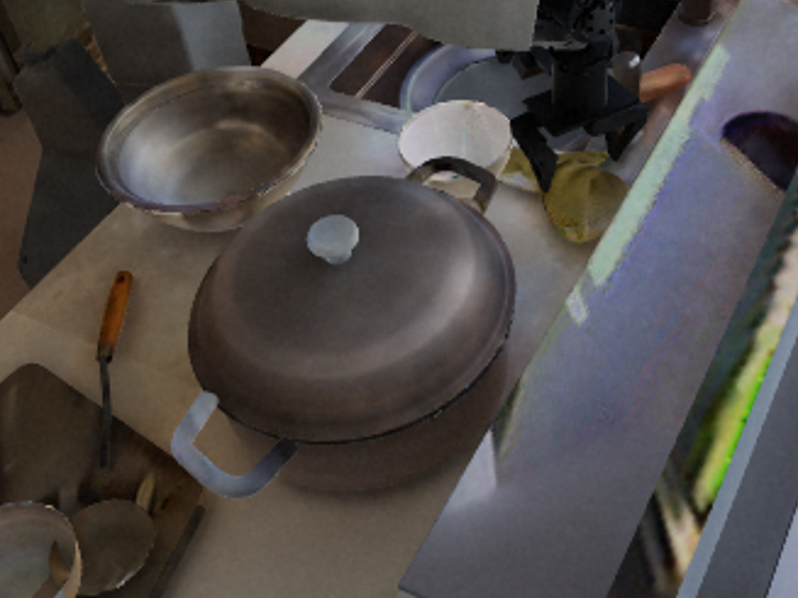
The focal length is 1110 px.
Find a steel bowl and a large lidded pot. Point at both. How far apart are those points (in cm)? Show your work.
Steel bowl: pixel (196, 142), depth ≈ 138.0 cm
Large lidded pot: pixel (333, 342), depth ≈ 95.0 cm
Difference across the image ≈ 29.9 cm
Depth difference = 138.0 - 95.0 = 43.0 cm
Straight-line distance = √(difference across the image² + depth difference²) = √(29.9² + 43.0²) = 52.4 cm
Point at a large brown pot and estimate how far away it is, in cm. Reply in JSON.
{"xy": [420, 443], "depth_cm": 98.5}
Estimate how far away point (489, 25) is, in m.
1.045
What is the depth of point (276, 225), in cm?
105.4
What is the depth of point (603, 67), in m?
1.088
